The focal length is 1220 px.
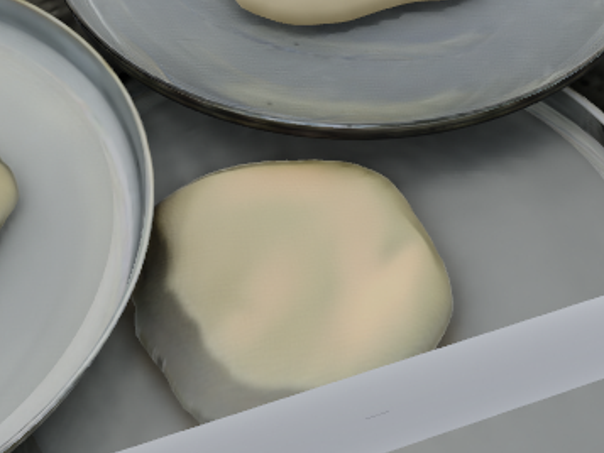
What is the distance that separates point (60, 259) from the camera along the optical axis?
0.574 metres

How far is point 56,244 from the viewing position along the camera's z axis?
580mm

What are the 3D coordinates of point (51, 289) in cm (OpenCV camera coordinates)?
(-11.4, 2.9, 56.4)

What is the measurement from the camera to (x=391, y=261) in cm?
56.6

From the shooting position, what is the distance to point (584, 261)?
58.5 cm

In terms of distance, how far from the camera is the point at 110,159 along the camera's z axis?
2.004ft

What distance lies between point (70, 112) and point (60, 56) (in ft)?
0.134

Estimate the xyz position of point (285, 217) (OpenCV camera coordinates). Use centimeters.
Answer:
(-0.8, -0.4, 58.1)

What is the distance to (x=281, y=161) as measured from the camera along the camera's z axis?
61.4 cm

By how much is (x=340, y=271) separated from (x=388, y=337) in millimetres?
40

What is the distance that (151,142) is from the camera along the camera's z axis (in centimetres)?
63.8

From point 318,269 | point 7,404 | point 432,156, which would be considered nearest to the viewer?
point 7,404

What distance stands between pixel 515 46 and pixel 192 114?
0.175 m

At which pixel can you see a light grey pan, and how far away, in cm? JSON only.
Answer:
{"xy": [22, 316], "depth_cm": 55.5}

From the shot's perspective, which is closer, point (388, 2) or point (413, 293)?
point (413, 293)

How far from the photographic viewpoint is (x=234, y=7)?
2.205 ft

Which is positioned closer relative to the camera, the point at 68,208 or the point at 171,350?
the point at 171,350

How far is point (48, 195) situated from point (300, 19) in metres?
0.162
